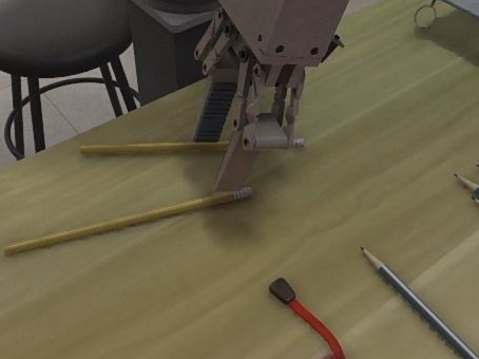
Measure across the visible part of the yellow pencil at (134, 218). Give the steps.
Real size ≈ 18.9 cm
Edges: (4, 249), (252, 190)
Apparent size = sqrt((252 - 4)^2 + (249 - 190)^2) = 255 px
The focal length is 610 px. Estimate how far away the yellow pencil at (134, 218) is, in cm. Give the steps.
Depth = focal length * real size / apparent size = 610 * 18.9 / 255 = 45.2 cm
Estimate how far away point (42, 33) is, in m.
1.17
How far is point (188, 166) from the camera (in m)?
0.51
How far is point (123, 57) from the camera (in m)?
1.91
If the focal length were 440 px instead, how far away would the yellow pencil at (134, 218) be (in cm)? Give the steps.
Depth = focal length * real size / apparent size = 440 * 18.9 / 255 = 32.6 cm
